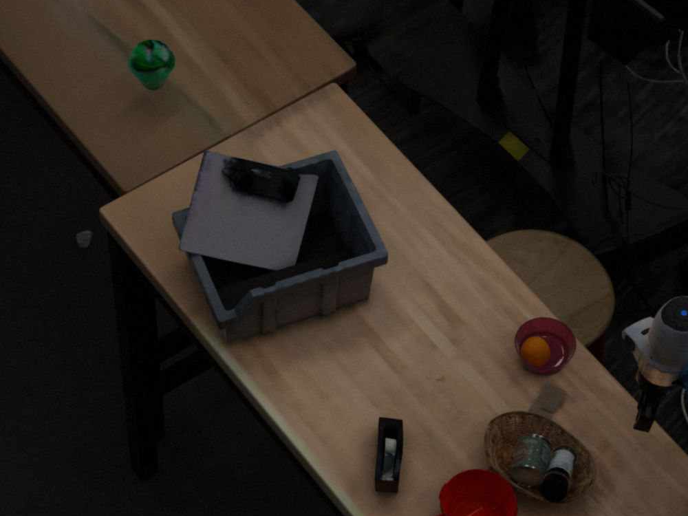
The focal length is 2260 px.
Give the depth of the black tape dispenser near (387, 433) relative to the camera. Roughly is fine. Spell it out. four hundred twenty-four centimetres
Along the viewing direction, how far away is the seasoning bottle near (561, 459)? Roughly is fine. Spell it out. four hundred eighteen centimetres
Need depth of the grey plastic bin near (269, 314) from the camera. Roughly is fine. Spell it out. four hundred thirty-five centimetres
In this picture, how far from the camera is the flat rectangular panel near (266, 217)? Roughly is fine. Spell it out. four hundred forty-four centimetres
